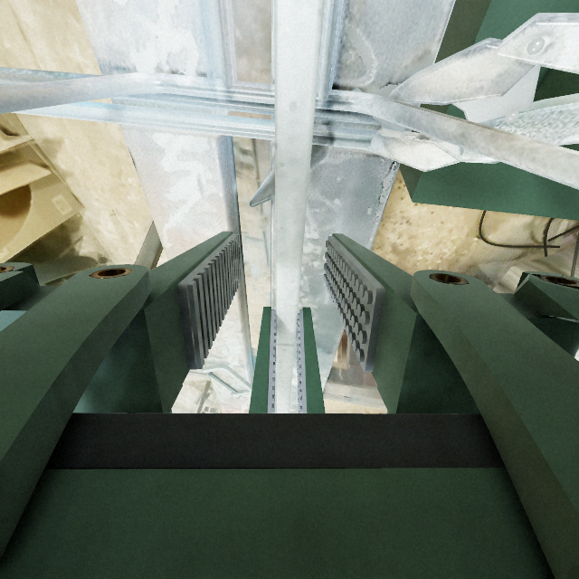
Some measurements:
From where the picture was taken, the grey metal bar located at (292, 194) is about 4.2 inches away.
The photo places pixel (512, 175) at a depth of 28.2 inches.
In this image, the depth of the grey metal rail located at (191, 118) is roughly 7.5 inches.
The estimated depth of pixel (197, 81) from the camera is 6.7 inches.
